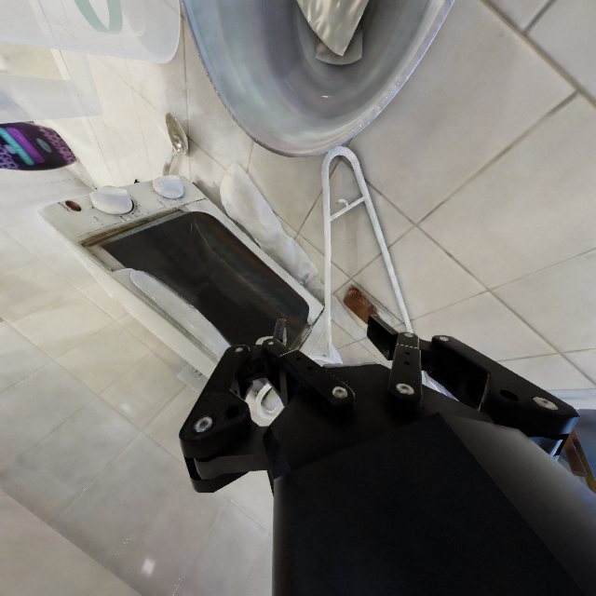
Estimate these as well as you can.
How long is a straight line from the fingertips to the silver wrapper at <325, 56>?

22.4 cm

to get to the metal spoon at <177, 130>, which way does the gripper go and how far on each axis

Left by 20.4 cm, up by 23.8 cm, forward by 19.3 cm

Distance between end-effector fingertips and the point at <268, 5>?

26.8 cm

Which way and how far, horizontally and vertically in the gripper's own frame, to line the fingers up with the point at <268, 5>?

Left by 4.7 cm, up by 25.8 cm

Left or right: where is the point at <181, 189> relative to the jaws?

Left

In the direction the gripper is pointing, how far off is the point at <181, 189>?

16.6 cm

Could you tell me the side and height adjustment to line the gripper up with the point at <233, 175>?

Left by 11.6 cm, up by 16.9 cm

